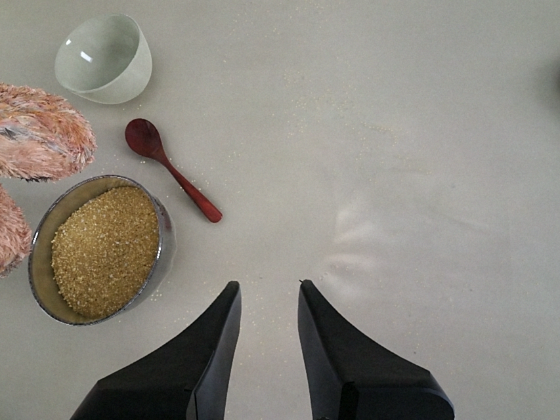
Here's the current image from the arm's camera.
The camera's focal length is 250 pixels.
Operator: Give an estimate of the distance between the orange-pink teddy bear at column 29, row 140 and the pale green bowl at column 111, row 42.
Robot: 30.7 cm
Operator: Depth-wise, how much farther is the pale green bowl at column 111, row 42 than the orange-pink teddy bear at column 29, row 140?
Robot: 21.3 cm
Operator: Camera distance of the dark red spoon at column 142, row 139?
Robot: 32.7 cm
